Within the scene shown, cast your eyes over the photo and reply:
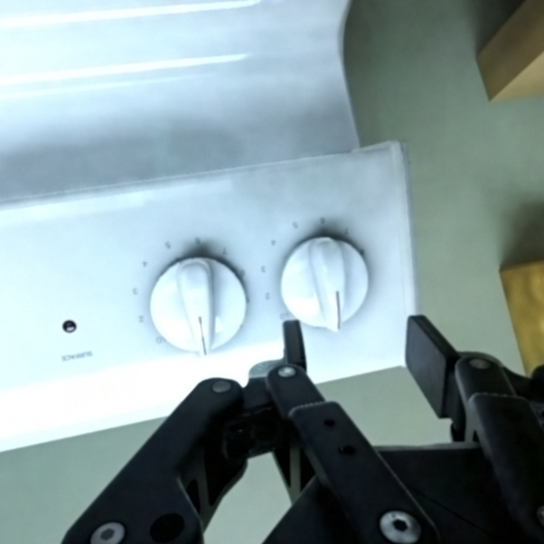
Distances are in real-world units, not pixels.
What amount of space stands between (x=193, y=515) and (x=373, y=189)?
0.208 m

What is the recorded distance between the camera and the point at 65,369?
0.232 metres

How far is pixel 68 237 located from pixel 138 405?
10.2cm

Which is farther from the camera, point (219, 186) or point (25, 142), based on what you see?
point (25, 142)

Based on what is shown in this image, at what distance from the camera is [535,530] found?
64 mm

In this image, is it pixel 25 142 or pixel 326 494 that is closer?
pixel 326 494

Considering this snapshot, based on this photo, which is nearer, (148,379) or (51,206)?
(51,206)

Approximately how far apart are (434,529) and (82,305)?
8.21 inches

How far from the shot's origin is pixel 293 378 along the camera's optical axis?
11.6 cm

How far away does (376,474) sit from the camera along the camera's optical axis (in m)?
0.075

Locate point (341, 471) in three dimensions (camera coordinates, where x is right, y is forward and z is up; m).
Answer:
(0.013, 0.076, -0.036)

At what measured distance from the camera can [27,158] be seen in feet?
0.913

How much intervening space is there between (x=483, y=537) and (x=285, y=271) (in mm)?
175

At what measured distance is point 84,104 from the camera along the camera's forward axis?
0.289 m

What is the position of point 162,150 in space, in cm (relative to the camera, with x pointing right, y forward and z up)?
(-7.5, 29.0, 8.3)

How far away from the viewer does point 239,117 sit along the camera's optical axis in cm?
30.1

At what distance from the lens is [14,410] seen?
231mm
